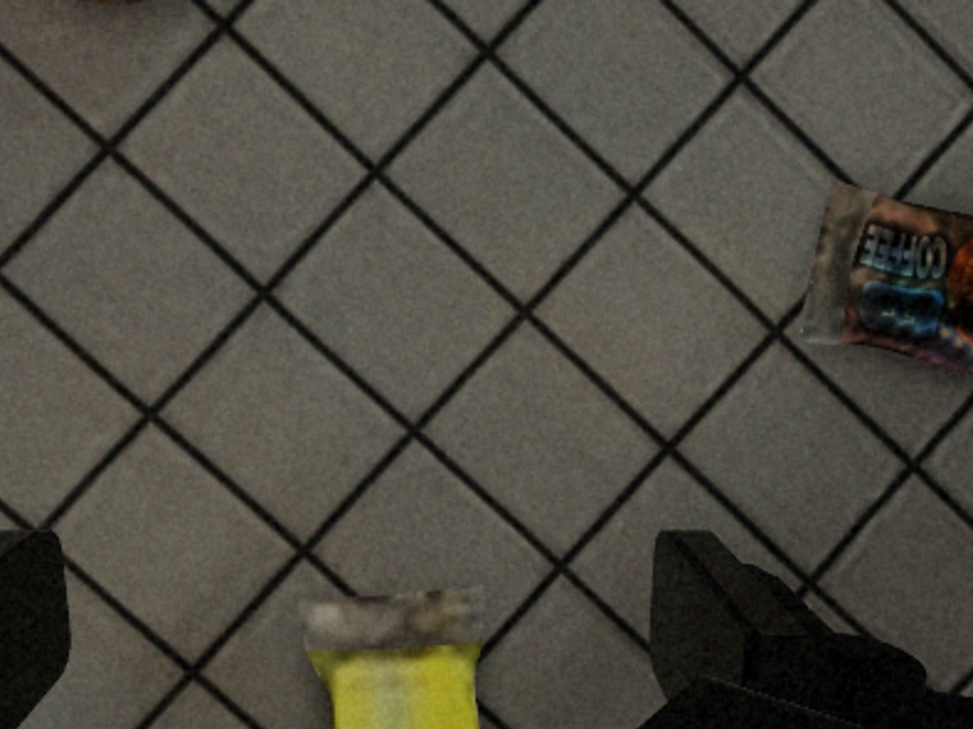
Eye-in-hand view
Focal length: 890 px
Prompt: To aim at the dark brown wrapped candy at (939, 304), where should the TCP go, across and up or down?
Response: Right 0.129 meters, up 0.036 meters

Prompt: The yellow wrapped candy at (424, 708) is the target. How far do I shift sideways and vertically to align?
Response: Right 0.009 meters, down 0.054 meters

Prompt: For the fingers to point straight at the spot at pixel (597, 203), how much horizontal and vertical travel is needed?
Response: Right 0.050 meters, up 0.059 meters

Prompt: Along the gripper's pointing direction, would the yellow wrapped candy at (424, 708) lie beyond a 0.045 meters advance?
Response: Yes

Prompt: Estimate depth: the dark brown wrapped candy at (939, 304).
Response: 0.206 meters

Prompt: How much more forward travel do the fingers need to be level with the spot at pixel (597, 203)?
Response: 0.090 meters

